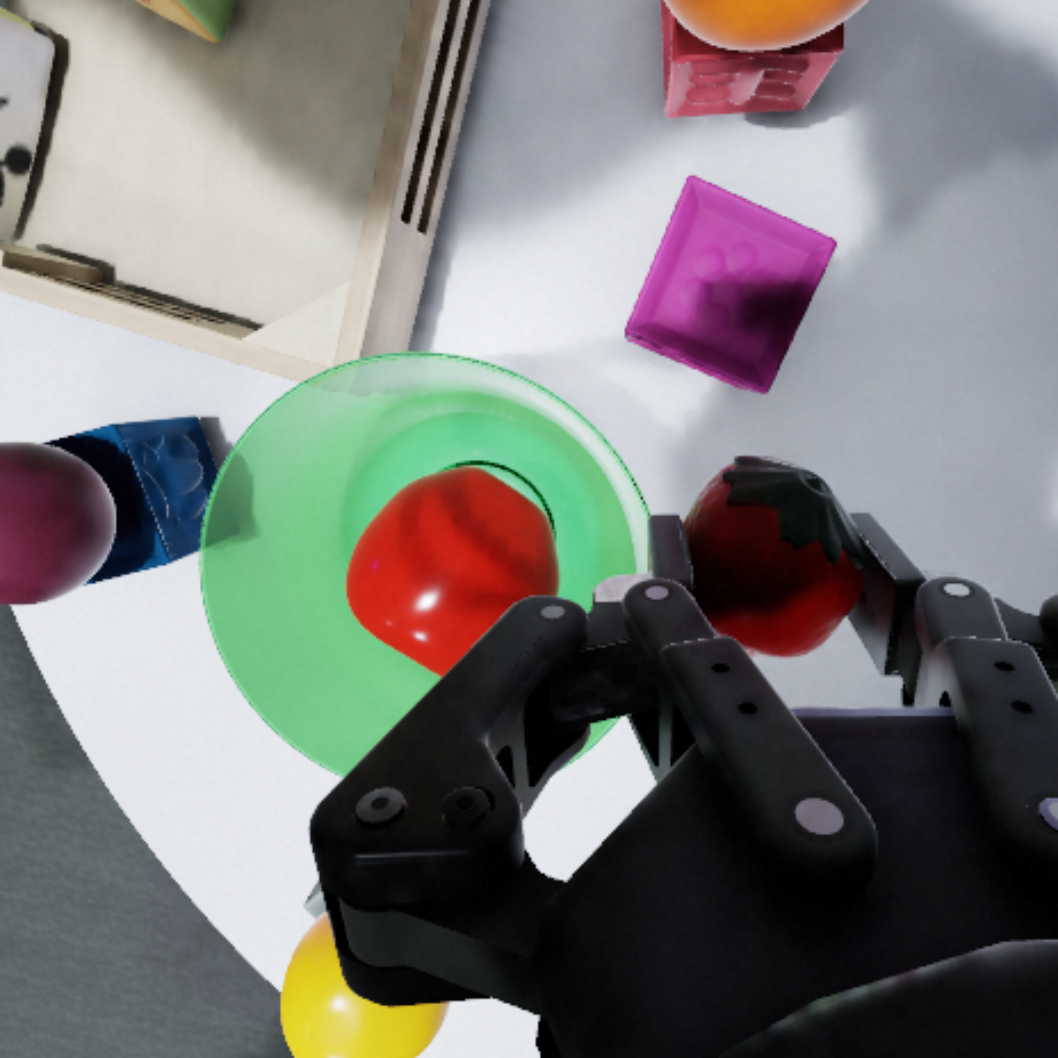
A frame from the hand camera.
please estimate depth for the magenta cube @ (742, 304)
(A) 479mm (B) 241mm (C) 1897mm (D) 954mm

B

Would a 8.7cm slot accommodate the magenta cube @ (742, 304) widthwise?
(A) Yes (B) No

A

